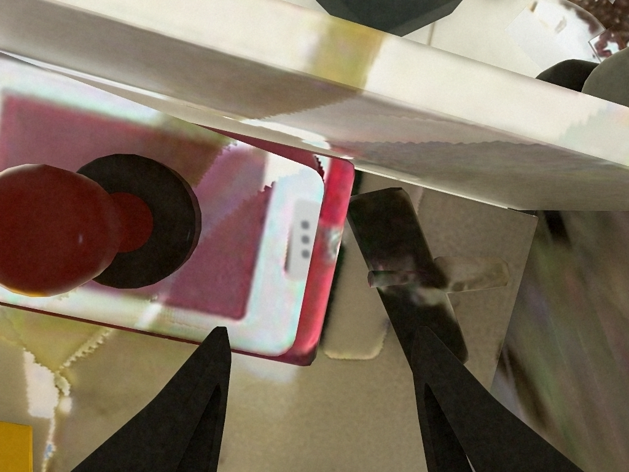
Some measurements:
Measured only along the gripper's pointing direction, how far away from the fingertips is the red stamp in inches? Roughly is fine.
1 inch
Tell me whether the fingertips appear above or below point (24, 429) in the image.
above
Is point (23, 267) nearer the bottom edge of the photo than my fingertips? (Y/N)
N
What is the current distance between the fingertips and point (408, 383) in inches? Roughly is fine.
4 inches
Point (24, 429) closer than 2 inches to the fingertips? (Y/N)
N
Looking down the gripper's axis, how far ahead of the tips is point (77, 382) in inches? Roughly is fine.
1 inch
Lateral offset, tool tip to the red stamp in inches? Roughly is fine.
2 inches to the left
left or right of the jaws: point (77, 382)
left
